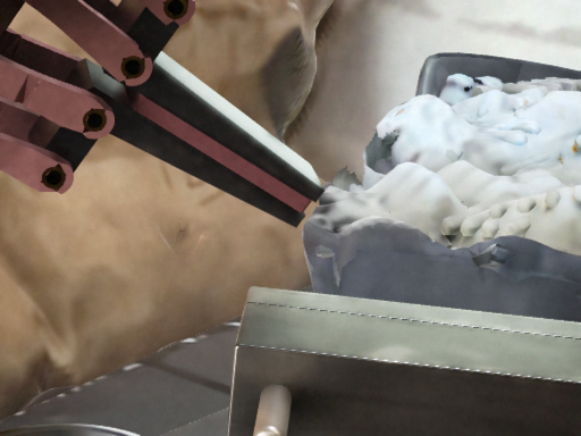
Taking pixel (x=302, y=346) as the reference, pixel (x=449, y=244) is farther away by 0.289 meters.
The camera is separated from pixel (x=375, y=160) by 0.801 meters.
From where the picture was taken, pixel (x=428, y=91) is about 0.866 meters away.
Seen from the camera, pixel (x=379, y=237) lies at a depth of 0.639 meters.
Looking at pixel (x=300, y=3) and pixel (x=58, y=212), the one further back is pixel (x=300, y=3).
